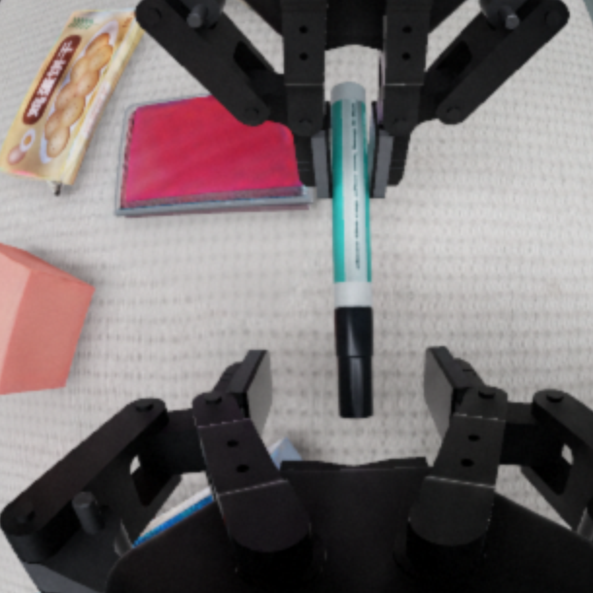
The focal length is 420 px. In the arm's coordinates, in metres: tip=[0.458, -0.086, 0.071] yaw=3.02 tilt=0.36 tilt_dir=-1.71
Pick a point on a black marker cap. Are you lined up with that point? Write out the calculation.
Black marker cap: pixel (348, 345)
Going straight down, the gripper lands at: (347, 374)
Offset right in the picture ≈ 0.001 m
Offset up in the picture ≈ 0.011 m
Picture right, in the arm's axes = (cos(yaw), sin(yaw)) = (cos(3.02), sin(3.02)) = (-0.993, 0.121)
Picture up, in the arm's axes = (-sin(yaw), cos(yaw)) = (-0.121, -0.993)
Move = offset right × picture right + offset up × picture up = 0.001 × (-0.993, 0.121) + 0.011 × (-0.121, -0.993) = (-0.002, -0.011) m
Goal = tip + move = (0.458, -0.086) + (-0.002, -0.011) = (0.456, -0.097) m
Distance to move = √((-0.002)² + (-0.011)²) = 0.011 m
Lined up (within 0.02 m)? 0.011 < 0.02, so yes
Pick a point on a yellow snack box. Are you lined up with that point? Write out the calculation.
Yellow snack box: pixel (34, 146)
Going straight down, the gripper lands at: (347, 374)
Offset right in the picture ≈ -0.218 m
Offset up in the picture ≈ 0.142 m
Picture right, in the arm's axes = (cos(yaw), sin(yaw)) = (cos(3.02), sin(3.02)) = (-0.993, 0.121)
Picture up, in the arm's axes = (-sin(yaw), cos(yaw)) = (-0.121, -0.993)
Move = offset right × picture right + offset up × picture up = -0.218 × (-0.993, 0.121) + 0.142 × (-0.121, -0.993) = (0.199, -0.167) m
Goal = tip + move = (0.458, -0.086) + (0.199, -0.167) = (0.657, -0.253) m
Distance to move = √(0.199² + (-0.167)²) = 0.260 m
Lined up (within 0.02 m)? 0.260 ≥ 0.02, so no
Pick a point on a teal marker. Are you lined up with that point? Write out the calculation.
Teal marker: pixel (347, 144)
Going straight down, the gripper lands at: (347, 374)
Offset right in the picture ≈ 0.002 m
Offset up in the picture ≈ 0.095 m
Picture right, in the arm's axes = (cos(yaw), sin(yaw)) = (cos(3.02), sin(3.02)) = (-0.993, 0.121)
Picture up, in the arm's axes = (-sin(yaw), cos(yaw)) = (-0.121, -0.993)
Move = offset right × picture right + offset up × picture up = 0.002 × (-0.993, 0.121) + 0.095 × (-0.121, -0.993) = (-0.013, -0.094) m
Goal = tip + move = (0.458, -0.086) + (-0.013, -0.094) = (0.445, -0.180) m
Distance to move = √((-0.013)² + (-0.094)²) = 0.095 m
Lined up (within 0.02 m)? 0.095 ≥ 0.02, so no
